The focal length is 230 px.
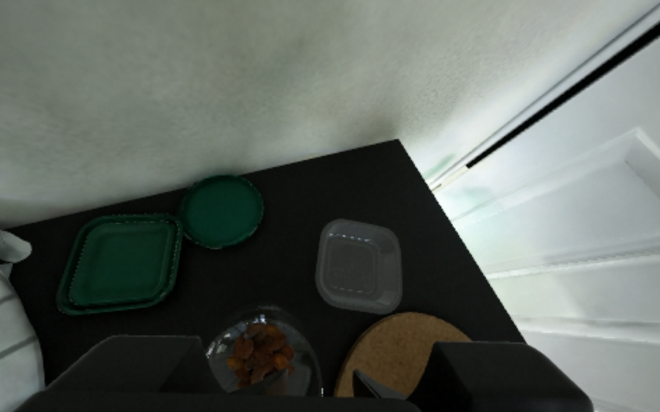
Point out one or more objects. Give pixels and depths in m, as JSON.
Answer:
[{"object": "green square tub lid", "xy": [141, 279], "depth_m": 0.209}, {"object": "clear plastic container", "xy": [352, 256], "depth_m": 0.269}, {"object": "green round plastic lid", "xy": [240, 205], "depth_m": 0.262}]

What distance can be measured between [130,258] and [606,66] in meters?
0.783

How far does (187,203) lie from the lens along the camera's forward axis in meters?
0.248

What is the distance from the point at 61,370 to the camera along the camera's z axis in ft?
0.574

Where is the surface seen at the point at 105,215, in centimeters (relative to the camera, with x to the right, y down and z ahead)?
(-23.6, 1.0, 22.6)

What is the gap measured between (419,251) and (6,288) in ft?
1.273

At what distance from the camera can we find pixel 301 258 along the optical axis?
257 millimetres

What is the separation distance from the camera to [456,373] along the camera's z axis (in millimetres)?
39

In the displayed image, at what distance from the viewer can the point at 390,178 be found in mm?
332

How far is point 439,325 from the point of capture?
0.832 feet

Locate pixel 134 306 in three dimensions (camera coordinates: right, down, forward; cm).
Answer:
(-17.5, 9.0, 19.5)

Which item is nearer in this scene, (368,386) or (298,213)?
(368,386)

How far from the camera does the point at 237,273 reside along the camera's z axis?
23.5 cm

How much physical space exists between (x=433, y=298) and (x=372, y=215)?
0.395 feet

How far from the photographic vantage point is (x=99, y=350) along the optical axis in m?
0.040

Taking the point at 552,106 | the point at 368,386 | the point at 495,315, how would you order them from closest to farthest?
the point at 368,386 < the point at 495,315 < the point at 552,106

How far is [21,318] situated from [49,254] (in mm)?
63

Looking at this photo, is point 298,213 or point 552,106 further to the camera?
point 552,106
